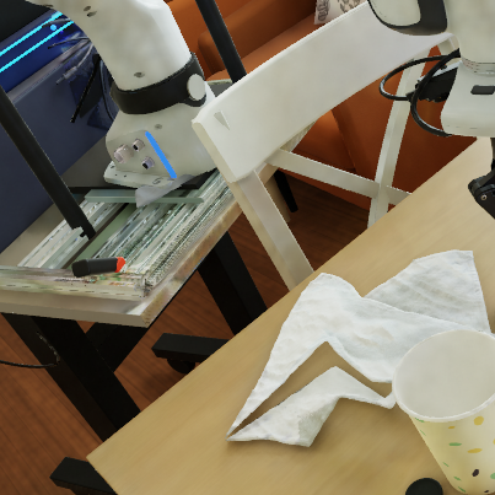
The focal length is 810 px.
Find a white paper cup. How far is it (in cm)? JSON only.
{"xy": [457, 419], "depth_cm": 56.5}
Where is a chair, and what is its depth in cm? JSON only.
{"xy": [285, 98], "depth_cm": 102.4}
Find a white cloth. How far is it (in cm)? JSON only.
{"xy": [441, 302], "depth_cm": 81.8}
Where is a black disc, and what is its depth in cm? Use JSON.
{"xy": [421, 494], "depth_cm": 65.8}
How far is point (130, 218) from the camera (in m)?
1.155
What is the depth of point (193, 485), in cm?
75.5
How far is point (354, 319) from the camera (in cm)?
81.5
